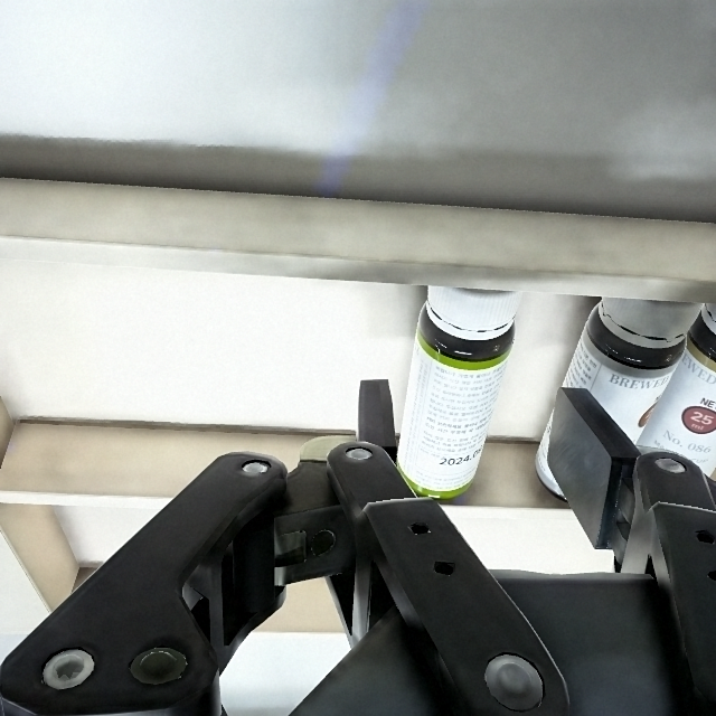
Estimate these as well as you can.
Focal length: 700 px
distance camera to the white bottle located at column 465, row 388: 16.8 cm.
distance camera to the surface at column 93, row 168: 15.6 cm.
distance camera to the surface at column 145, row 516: 25.3 cm.
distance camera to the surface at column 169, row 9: 13.3 cm.
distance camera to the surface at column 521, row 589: 9.6 cm.
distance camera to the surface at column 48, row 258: 14.1 cm.
